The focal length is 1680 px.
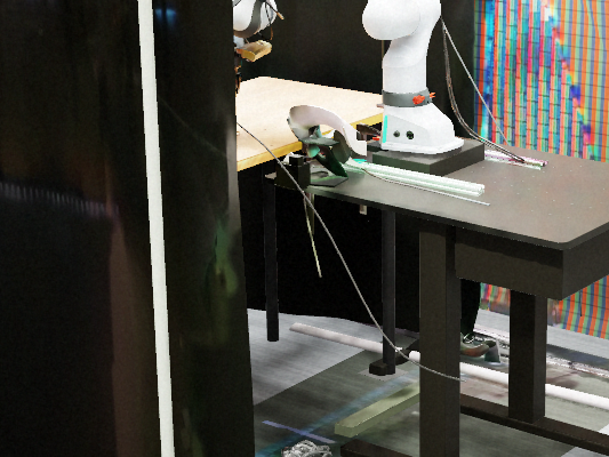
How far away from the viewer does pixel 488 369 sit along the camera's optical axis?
5125 millimetres

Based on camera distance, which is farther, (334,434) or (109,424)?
(334,434)

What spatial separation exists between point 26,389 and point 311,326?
1.393m

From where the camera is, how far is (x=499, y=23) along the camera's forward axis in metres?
5.021

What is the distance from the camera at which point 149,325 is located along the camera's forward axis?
4087 mm

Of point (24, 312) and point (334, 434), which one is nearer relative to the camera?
point (24, 312)

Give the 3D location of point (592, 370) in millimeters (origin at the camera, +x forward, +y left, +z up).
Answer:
(5149, -883, -436)

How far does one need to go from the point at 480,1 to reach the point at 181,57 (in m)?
1.498

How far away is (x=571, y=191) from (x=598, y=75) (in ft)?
2.801

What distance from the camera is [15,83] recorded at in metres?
4.162

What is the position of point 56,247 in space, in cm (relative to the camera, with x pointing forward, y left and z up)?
(422.8, 62.3, -4.7)

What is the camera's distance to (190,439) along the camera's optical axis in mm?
4125

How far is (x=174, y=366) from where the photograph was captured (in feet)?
13.393

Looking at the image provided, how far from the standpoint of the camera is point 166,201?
396.0cm

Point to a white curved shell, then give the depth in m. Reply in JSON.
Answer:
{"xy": [302, 118], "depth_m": 4.165}

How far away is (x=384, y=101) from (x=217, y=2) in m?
0.719

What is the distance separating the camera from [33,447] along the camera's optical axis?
4.482 m
